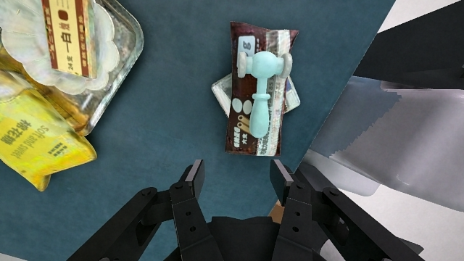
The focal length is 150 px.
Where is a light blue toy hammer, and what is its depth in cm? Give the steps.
Location: (264, 70)
Opposite edges: (264, 51), (264, 135)
Span in pixels = 135 - 51 = 84 px
Real span ≈ 11.6 cm
Depth = focal length × real span / span in pixels = 150 × 11.6 / 84 = 20.7 cm
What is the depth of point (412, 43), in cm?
33.8
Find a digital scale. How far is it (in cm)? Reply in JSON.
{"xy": [222, 89], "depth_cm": 24.7}
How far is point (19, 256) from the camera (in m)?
0.398
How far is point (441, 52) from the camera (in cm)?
27.9
